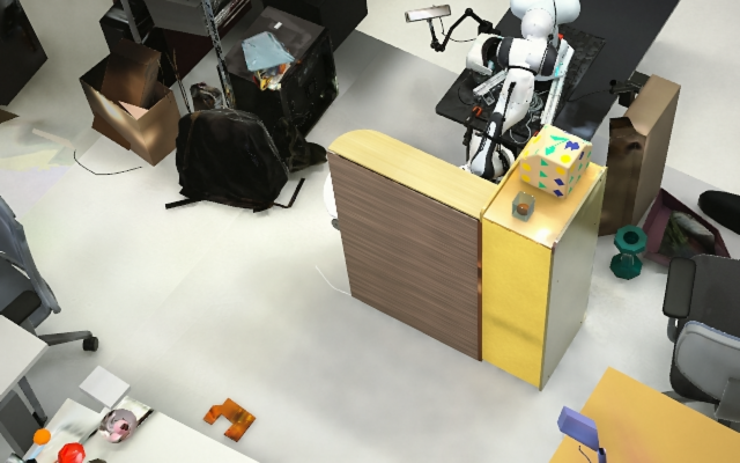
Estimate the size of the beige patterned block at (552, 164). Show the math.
True size ≈ 20.9 cm
Endpoints: (541, 189), (567, 133)
Size in pixels = √((567 − 541)² + (189 − 133)²) = 62 px
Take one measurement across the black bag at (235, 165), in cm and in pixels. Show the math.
True size ≈ 44.0 cm
Endpoints: (234, 207), (238, 110)
Size in pixels = √((238 − 234)² + (207 − 110)²) = 97 px
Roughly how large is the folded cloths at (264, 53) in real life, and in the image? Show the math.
True size ≈ 22.7 cm
Endpoints: (254, 36), (280, 80)
Size in pixels = √((280 − 254)² + (80 − 36)²) = 51 px
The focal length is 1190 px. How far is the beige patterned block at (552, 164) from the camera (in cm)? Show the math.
Depth = focal length × true size / size in pixels = 1190 × 20.9 / 62 = 401.1 cm
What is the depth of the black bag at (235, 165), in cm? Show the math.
Depth = focal length × true size / size in pixels = 1190 × 44.0 / 97 = 539.8 cm
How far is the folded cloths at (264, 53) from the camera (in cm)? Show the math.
Depth = focal length × true size / size in pixels = 1190 × 22.7 / 51 = 529.7 cm
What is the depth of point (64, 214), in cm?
541.9
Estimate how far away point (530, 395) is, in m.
4.725
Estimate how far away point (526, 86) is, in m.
4.107
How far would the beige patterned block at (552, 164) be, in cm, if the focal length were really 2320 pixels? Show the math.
Depth = focal length × true size / size in pixels = 2320 × 20.9 / 62 = 782.1 cm
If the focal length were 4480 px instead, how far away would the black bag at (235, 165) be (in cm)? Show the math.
Depth = focal length × true size / size in pixels = 4480 × 44.0 / 97 = 2032.2 cm
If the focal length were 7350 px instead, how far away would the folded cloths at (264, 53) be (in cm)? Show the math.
Depth = focal length × true size / size in pixels = 7350 × 22.7 / 51 = 3271.5 cm
